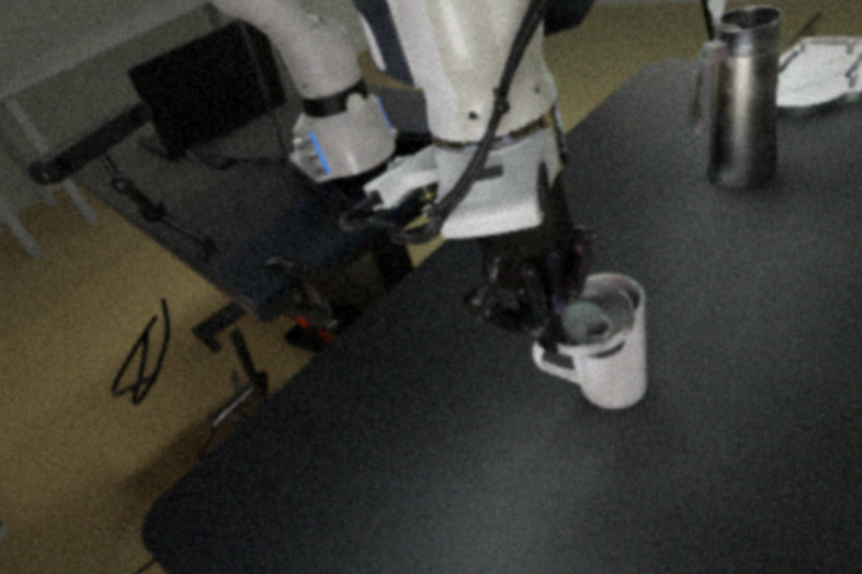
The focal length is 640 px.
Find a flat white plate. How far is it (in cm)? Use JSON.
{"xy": [818, 68], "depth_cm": 111.0}
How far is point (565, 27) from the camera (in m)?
0.474
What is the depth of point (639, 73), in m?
1.327
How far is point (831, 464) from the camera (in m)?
0.585
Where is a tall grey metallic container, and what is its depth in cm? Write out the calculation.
Position in the image: (738, 68)
Opposite edges: (730, 189), (738, 9)
Span in pixels = sqrt((738 - 730)**2 + (189 - 9)**2) = 180 px
Real span ~ 24.2 cm
Distance from the camera = focal length * real span / span in pixels = 640 * 24.2 / 180 = 86.0 cm
